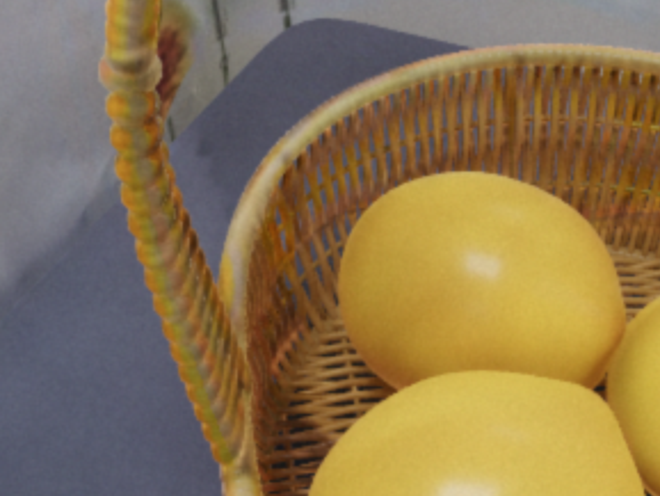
### If you stretched a string from the wicker basket near [227, 362] straight to the surface at [521, 104], how long would it be? Use inches.
~6.9 in

### How far is the surface at [498, 325] from me, looking through this camera? Use inches.
~10.3 in

### Report the depth value at the wicker basket near [227, 362]. Use inches.
~8.7 in

### From where the camera stands, is the surface at [435, 465] or the surface at [167, 232] closer?
the surface at [167, 232]

### how far is it the surface at [261, 257] to the surface at [250, 204]
Use inches.
~1.0 in

### What is the depth value of the surface at [261, 257]? Use inches.
~11.7 in

### For my depth test, please say which of the surface at [521, 104] and the surface at [250, 204] is the farther object.
the surface at [521, 104]

